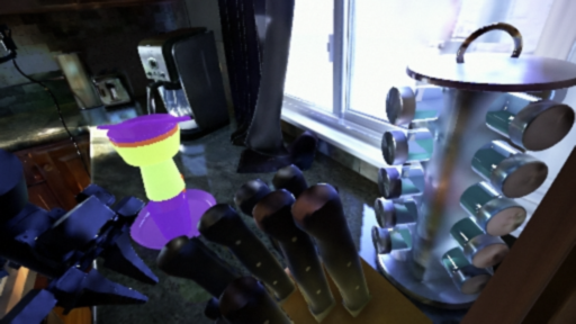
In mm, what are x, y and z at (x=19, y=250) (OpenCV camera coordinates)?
(-276, 91, 270)

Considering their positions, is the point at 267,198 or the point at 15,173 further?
the point at 15,173

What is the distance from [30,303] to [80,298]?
64 mm

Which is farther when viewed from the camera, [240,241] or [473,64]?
[473,64]

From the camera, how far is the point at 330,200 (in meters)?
0.119

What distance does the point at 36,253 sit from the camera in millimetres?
265

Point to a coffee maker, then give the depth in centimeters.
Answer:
[198,80], 93.6 centimeters

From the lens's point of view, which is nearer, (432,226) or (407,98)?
(407,98)

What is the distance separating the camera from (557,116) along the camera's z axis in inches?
9.05

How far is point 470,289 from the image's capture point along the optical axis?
1.162ft

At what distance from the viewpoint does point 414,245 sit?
0.401 m

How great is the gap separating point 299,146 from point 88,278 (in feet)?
1.945

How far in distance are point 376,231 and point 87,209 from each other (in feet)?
1.268

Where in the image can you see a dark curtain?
[251,42]

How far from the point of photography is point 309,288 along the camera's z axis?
0.172 m

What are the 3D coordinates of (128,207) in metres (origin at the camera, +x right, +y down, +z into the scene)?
(-0.215, 0.062, 0.355)

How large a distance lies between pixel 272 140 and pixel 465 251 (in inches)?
20.58

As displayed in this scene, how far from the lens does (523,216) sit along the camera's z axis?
29.0 cm

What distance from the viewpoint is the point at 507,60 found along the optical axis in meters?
0.285

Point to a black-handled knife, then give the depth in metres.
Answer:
(228,234), 0.158 metres
